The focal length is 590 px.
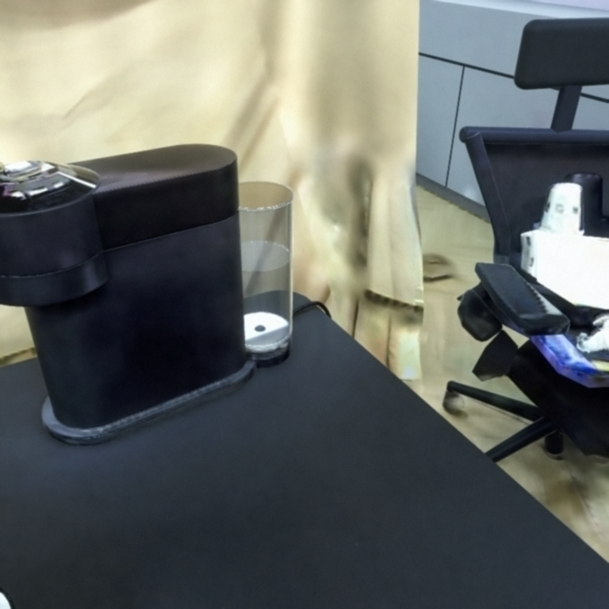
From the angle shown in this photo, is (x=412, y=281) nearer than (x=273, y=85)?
No

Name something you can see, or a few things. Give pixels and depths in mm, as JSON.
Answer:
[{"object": "black coffee machine", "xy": [105, 342], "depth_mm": 638}]

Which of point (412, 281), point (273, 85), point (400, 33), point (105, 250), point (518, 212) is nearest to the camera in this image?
point (105, 250)

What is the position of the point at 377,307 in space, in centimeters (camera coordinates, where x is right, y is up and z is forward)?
(14.4, -0.5, 116.8)

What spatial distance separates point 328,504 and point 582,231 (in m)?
0.92

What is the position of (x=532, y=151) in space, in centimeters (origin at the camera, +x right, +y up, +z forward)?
(51.5, 34.5, 133.0)

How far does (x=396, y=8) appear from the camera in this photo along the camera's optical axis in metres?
0.85

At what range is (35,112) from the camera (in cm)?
76.3

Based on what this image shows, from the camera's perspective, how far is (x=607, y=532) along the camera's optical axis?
1455 millimetres

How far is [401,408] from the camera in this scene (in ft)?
2.44

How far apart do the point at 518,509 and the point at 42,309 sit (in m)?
0.53

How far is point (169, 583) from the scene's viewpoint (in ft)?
1.77

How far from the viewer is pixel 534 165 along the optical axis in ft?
4.41

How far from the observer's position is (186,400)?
73.0cm

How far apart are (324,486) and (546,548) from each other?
227 millimetres

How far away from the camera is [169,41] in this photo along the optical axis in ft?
2.71

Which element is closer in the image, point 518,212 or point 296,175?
point 296,175

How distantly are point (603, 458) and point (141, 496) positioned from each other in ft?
3.07
